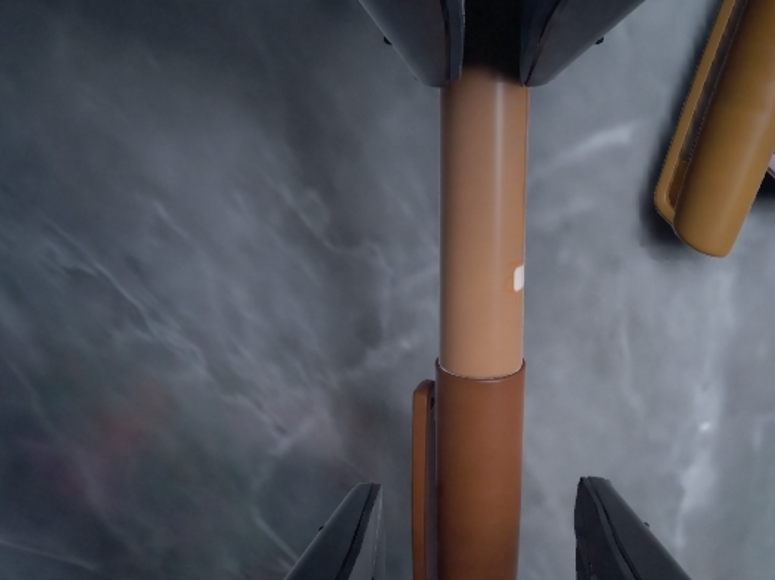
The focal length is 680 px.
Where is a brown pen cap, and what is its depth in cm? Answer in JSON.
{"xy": [481, 502], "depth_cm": 10.0}
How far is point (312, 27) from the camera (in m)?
0.120
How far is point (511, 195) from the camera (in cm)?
8.4
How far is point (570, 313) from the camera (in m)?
0.142
